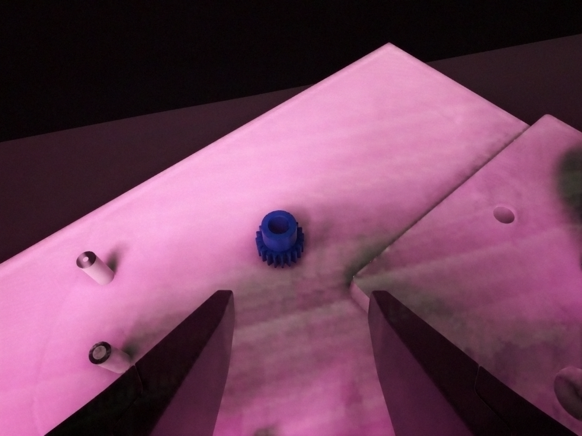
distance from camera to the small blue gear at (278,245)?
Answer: 154 mm
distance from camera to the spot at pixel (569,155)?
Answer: 182 mm
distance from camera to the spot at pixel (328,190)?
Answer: 189 mm
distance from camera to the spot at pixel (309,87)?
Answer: 232 mm
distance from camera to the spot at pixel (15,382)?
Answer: 142 mm
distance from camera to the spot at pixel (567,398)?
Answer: 136 mm
